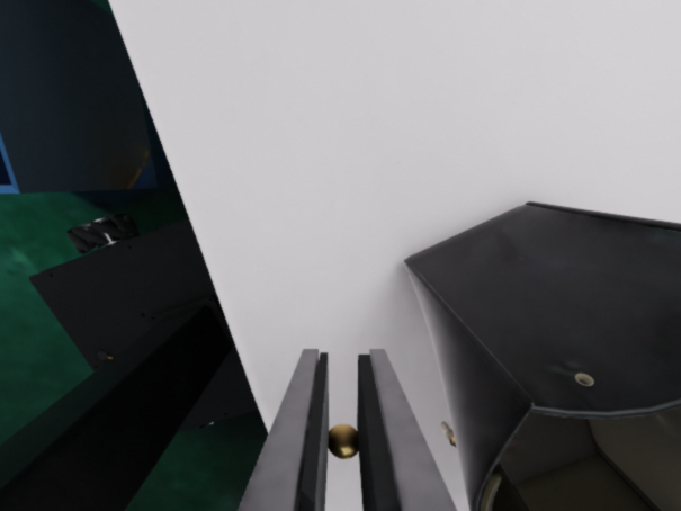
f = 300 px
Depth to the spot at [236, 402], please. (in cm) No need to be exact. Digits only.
81
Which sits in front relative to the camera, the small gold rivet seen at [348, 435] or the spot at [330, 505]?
small gold rivet seen at [348, 435]
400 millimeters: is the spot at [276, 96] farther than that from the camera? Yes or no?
No
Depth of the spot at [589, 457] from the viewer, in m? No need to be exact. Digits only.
0.25
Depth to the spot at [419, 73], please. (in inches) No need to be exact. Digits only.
8
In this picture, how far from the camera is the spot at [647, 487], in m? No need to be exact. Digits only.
0.20
